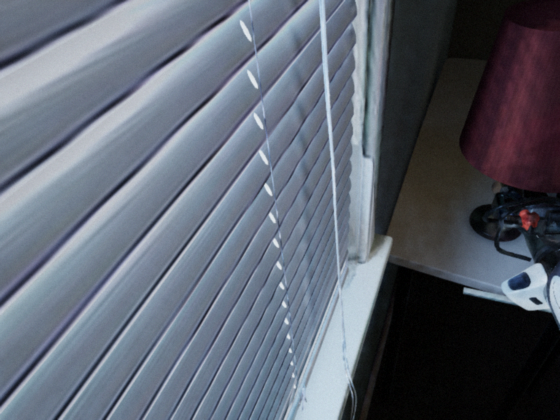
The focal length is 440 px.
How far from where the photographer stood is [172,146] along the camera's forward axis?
15.5 cm

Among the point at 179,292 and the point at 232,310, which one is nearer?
the point at 179,292

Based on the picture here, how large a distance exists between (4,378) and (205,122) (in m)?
0.104

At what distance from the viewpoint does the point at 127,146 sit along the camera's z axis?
12.9cm

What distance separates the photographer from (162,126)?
142mm

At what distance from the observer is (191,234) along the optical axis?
17.0 centimetres

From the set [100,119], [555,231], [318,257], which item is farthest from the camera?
[555,231]

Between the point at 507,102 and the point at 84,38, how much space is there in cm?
62.6

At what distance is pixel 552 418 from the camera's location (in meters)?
1.196

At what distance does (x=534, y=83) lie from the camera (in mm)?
577

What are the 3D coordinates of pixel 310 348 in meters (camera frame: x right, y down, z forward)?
(0.030, 0.134, 0.431)

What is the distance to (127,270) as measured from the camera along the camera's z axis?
0.144m

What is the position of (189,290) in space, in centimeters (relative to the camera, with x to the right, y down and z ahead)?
(-3.6, 3.2, 17.8)

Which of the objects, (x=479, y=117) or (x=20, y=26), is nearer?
(x=20, y=26)

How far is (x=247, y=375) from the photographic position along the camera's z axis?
0.264m

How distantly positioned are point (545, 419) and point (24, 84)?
146.6 centimetres

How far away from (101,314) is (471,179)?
93.1 cm
